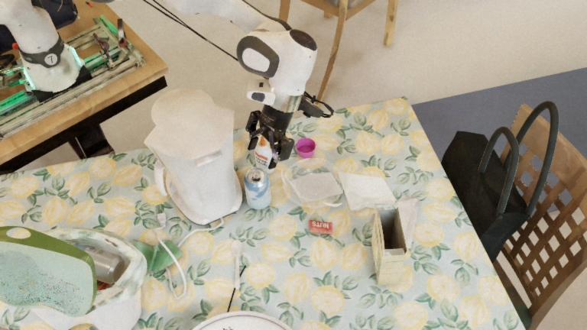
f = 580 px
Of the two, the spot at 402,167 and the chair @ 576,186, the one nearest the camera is the chair @ 576,186.
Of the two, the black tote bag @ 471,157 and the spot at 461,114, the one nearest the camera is the black tote bag @ 471,157.
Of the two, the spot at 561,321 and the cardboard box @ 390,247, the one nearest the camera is the cardboard box @ 390,247.
